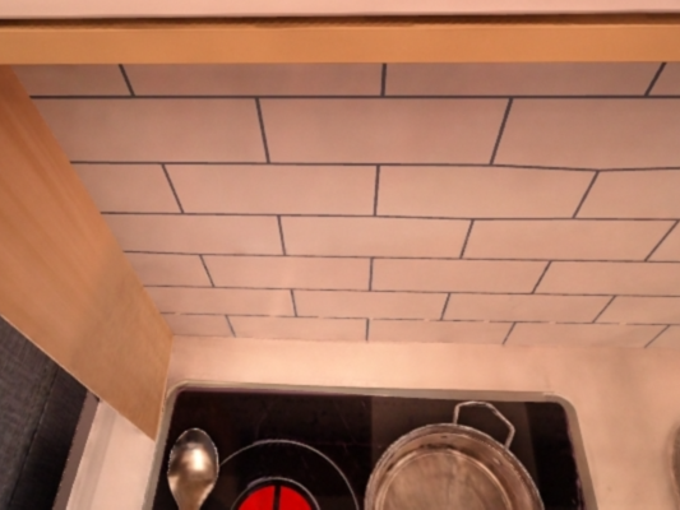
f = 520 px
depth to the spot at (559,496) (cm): 32.3
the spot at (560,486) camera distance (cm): 32.7
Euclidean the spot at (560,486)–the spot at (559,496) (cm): 0.6
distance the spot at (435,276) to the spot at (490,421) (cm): 11.4
